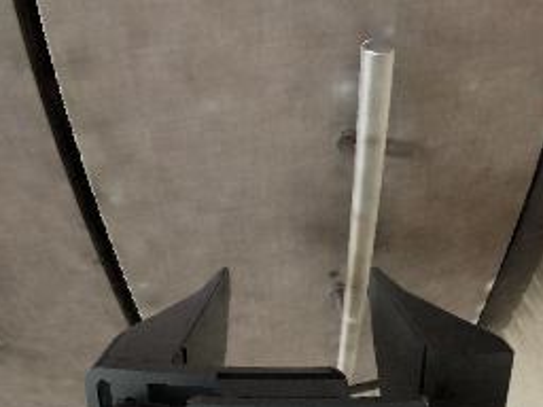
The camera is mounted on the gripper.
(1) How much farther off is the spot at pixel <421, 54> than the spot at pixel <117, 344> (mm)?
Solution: Around 52 mm.
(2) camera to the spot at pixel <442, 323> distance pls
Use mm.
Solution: Around 137 mm.
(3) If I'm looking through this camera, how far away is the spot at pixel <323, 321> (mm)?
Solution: Around 283 mm.
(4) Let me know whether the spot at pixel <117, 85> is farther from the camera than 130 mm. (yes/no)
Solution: Yes.
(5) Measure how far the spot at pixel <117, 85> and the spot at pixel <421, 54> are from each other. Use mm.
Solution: Around 107 mm.
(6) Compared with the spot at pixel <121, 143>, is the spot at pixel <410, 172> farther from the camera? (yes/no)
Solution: Yes.
